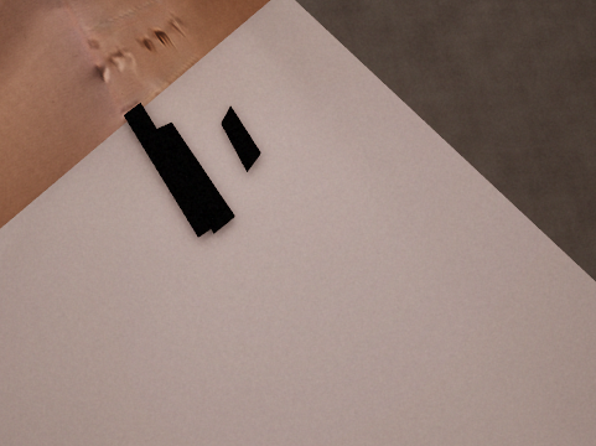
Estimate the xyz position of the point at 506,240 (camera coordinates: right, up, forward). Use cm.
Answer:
(26.8, -2.3, 134.7)

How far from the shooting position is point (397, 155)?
137.1cm

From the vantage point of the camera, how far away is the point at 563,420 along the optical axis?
50.42 inches

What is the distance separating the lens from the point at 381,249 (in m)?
1.33

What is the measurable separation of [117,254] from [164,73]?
25.5 cm

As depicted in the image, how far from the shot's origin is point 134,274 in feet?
4.24

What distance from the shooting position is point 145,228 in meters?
1.31

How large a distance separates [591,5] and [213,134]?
127.3 centimetres

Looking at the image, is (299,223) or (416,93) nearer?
(299,223)

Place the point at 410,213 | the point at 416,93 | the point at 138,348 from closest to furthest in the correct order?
the point at 138,348
the point at 410,213
the point at 416,93

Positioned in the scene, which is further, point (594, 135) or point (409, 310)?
point (594, 135)

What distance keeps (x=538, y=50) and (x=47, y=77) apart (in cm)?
125.7

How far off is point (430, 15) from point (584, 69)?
1.151ft

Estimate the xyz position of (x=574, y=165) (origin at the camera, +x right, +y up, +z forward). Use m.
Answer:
(0.578, 0.120, 2.194)

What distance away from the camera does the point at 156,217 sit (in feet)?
4.32

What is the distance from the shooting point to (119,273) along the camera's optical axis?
4.237 feet

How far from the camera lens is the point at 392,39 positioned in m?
2.25
